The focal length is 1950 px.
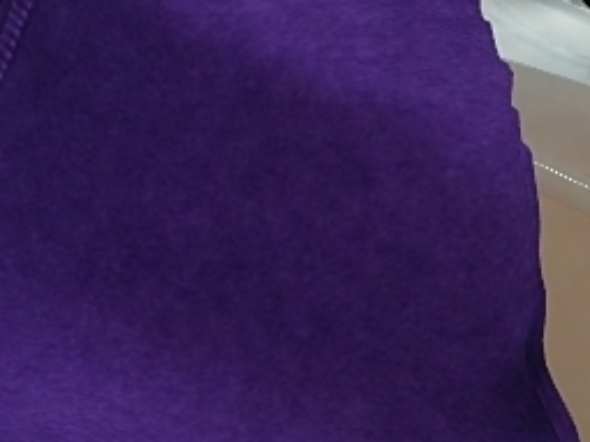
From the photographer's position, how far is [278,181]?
1.048ft

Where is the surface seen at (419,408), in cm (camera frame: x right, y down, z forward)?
(2.0, 3.0, 31.3)

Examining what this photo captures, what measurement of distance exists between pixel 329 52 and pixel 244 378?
2.21 inches

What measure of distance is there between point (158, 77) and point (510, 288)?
0.07 meters

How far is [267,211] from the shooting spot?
0.32 m

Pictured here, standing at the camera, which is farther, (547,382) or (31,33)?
(31,33)

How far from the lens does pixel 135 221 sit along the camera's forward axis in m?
0.33

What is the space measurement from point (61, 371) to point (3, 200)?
0.03 meters

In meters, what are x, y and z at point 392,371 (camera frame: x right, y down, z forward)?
(0.016, 0.024, 0.315)

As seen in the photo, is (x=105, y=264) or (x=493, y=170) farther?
(x=105, y=264)

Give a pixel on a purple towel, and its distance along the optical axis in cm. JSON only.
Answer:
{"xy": [264, 163], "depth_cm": 32.0}

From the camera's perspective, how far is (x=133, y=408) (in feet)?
1.07

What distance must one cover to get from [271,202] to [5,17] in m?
0.06

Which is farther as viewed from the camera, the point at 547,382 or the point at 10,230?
the point at 10,230

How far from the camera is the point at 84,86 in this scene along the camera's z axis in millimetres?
330

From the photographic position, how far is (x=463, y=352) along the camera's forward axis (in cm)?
31.0

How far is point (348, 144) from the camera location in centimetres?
31.5

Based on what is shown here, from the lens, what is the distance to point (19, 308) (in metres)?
0.34
